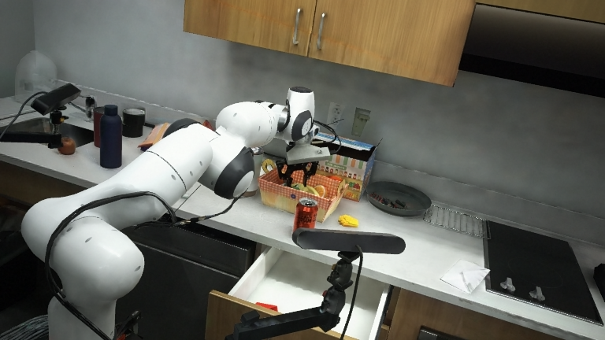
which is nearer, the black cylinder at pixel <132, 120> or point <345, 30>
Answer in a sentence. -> Of the black cylinder at pixel <132, 120> and point <345, 30>, the one in front from the camera's view is point <345, 30>.
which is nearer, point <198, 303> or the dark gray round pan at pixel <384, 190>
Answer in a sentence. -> Of point <198, 303> and the dark gray round pan at pixel <384, 190>, the one in front from the camera's view is point <198, 303>.
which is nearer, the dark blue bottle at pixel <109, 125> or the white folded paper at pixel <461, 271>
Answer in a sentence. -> Of the dark blue bottle at pixel <109, 125> and the white folded paper at pixel <461, 271>, the one in front from the camera's view is the white folded paper.
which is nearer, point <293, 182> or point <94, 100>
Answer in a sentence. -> Of point <293, 182> and point <94, 100>, the one in front from the camera's view is point <293, 182>.
